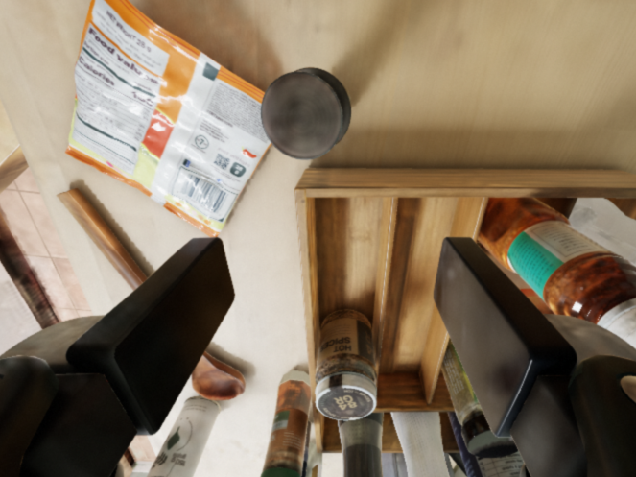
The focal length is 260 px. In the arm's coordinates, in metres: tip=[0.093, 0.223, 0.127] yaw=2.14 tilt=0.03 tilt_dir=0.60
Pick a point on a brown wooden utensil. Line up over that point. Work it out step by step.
Brown wooden utensil: pixel (128, 265)
Spot straight below the gripper: (342, 153)
Offset right in the image ≈ -0.208 m
Offset up in the image ≈ -0.106 m
Image right, in the arm's axes = (cos(yaw), sin(yaw)) = (cos(2.14), sin(2.14)) = (-0.539, 0.842)
Image up, in the arm's axes = (-sin(yaw), cos(yaw)) = (-0.842, -0.539)
Move = offset right × image right + offset up × image up = -0.208 × (-0.539, 0.842) + (-0.106) × (-0.842, -0.539) = (0.201, -0.118) m
New position = tip + move = (0.093, 0.223) + (0.201, -0.118) = (0.294, 0.105) m
Length of the move = √(0.201² + (-0.118)²) = 0.233 m
Lined up before the move (within 0.02 m)? 0.233 ≥ 0.02, so no
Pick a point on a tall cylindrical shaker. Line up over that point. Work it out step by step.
Tall cylindrical shaker: pixel (176, 474)
Spot straight below the gripper: (342, 153)
Offset right in the image ≈ -0.191 m
Offset up in the image ≈ -0.345 m
Image right, in the arm's axes = (cos(yaw), sin(yaw)) = (cos(2.14), sin(2.14)) = (-0.539, 0.842)
Image up, in the arm's axes = (-sin(yaw), cos(yaw)) = (-0.842, -0.539)
Move = offset right × image right + offset up × image up = -0.191 × (-0.539, 0.842) + (-0.345) × (-0.842, -0.539) = (0.393, 0.025) m
New position = tip + move = (0.093, 0.223) + (0.393, 0.025) = (0.486, 0.248) m
Length of the move = √(0.393² + 0.025²) = 0.394 m
Lined up before the move (within 0.02 m)? 0.394 ≥ 0.02, so no
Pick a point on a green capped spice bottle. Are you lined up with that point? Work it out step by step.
Green capped spice bottle: pixel (293, 422)
Spot straight below the gripper: (342, 153)
Offset right in the image ≈ -0.055 m
Offset up in the image ≈ -0.282 m
Image right, in the arm's axes = (cos(yaw), sin(yaw)) = (cos(2.14), sin(2.14)) = (-0.539, 0.842)
Image up, in the arm's axes = (-sin(yaw), cos(yaw)) = (-0.842, -0.539)
Move = offset right × image right + offset up × image up = -0.055 × (-0.539, 0.842) + (-0.282) × (-0.842, -0.539) = (0.267, 0.106) m
New position = tip + move = (0.093, 0.223) + (0.267, 0.106) = (0.360, 0.329) m
Length of the move = √(0.267² + 0.106²) = 0.287 m
Lined up (within 0.02 m)? 0.287 ≥ 0.02, so no
